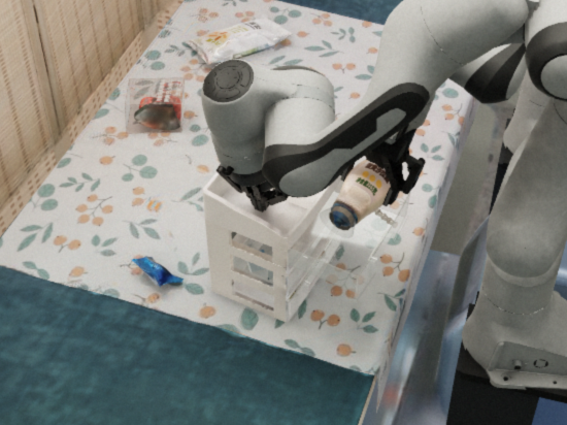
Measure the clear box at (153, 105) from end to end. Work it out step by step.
Actual size ≈ 11.5 cm
Edges: (124, 106), (184, 105)
Size in the image = sqrt((184 - 124)^2 + (106 - 105)^2) = 60 px
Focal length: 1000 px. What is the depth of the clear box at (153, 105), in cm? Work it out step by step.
Distance from the camera = focal length * actual size / size in the image = 1000 * 11.5 / 60 = 191.7 cm
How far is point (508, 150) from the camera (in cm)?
200.1
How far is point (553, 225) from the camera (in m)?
1.341
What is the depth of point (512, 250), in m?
1.343
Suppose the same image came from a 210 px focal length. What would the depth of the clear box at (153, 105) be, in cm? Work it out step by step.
Distance from the camera = focal length * actual size / size in the image = 210 * 11.5 / 60 = 40.2 cm
